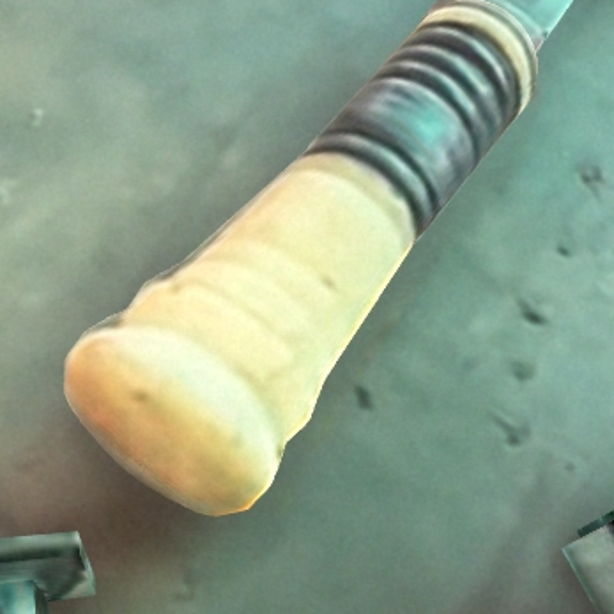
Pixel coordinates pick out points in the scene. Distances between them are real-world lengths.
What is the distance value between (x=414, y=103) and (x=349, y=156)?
0.016 meters

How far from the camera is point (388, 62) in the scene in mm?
161

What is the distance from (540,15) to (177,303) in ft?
0.341

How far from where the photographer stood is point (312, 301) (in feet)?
0.424

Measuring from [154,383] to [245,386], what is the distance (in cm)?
1.2

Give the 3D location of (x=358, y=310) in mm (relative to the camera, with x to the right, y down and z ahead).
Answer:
(8, 1, 138)

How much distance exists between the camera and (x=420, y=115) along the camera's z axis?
15.0cm

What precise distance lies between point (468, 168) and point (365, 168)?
24 mm

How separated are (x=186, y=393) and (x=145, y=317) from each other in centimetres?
1.4

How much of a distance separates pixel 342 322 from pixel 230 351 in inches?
0.85

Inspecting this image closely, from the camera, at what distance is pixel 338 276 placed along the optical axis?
13.3 centimetres

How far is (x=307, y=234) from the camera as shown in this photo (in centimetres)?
13.3

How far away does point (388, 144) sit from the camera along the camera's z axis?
145 millimetres

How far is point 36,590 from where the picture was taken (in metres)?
0.118

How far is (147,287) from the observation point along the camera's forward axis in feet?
0.424

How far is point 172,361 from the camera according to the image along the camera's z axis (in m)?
0.115

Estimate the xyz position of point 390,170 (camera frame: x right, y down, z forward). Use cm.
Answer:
(1.3, -2.2, 14.4)

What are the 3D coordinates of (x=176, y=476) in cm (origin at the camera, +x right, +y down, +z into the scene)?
(-1.8, 2.3, 12.1)
